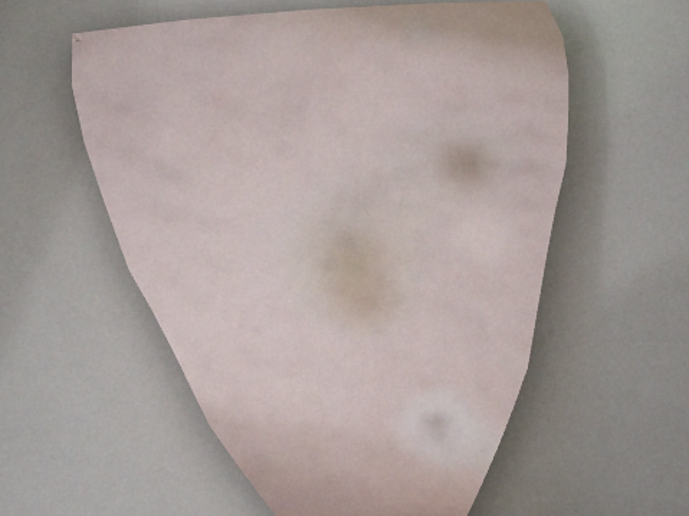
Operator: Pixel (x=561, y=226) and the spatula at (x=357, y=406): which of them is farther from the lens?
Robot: Pixel (x=561, y=226)
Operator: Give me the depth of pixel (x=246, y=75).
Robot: 0.175 m
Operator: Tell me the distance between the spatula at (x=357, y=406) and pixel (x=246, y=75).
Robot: 0.089 m
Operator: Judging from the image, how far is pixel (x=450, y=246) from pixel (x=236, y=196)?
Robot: 0.051 m
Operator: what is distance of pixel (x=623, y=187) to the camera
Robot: 0.177 m
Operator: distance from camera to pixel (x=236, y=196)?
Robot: 0.160 m
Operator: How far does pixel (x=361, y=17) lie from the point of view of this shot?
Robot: 0.183 m
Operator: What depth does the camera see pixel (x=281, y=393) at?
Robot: 0.141 m
